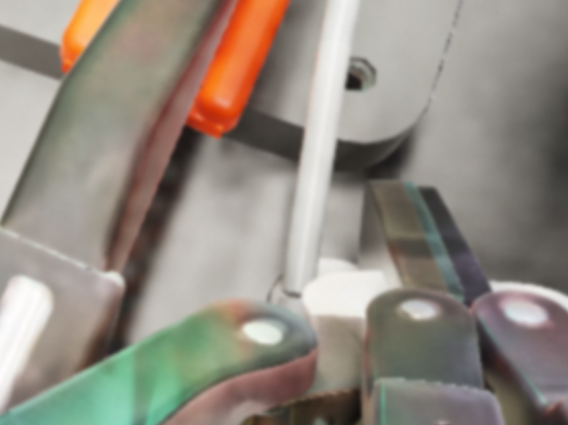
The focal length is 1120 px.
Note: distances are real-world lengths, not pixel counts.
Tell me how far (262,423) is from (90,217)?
1.34 inches

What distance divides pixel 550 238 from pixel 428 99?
0.031m

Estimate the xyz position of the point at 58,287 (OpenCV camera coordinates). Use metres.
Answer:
(-0.027, 0.009, 0.130)

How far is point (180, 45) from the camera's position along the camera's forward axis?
0.494ft

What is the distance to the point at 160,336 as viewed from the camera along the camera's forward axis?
0.391 feet

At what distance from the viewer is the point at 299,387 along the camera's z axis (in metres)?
0.120

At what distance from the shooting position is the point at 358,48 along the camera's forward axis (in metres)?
0.183

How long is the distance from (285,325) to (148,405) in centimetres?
2.2

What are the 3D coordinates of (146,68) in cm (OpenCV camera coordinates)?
(-1.8, -1.9, 14.6)

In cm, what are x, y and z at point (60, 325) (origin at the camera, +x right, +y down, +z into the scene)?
(-2.6, 1.3, 12.9)

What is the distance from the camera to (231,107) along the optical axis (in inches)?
6.51

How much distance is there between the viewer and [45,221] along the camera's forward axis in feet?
0.440

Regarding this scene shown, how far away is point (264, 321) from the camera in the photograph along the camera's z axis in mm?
124

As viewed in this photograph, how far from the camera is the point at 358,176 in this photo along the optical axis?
0.188 metres

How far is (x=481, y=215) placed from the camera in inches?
7.39
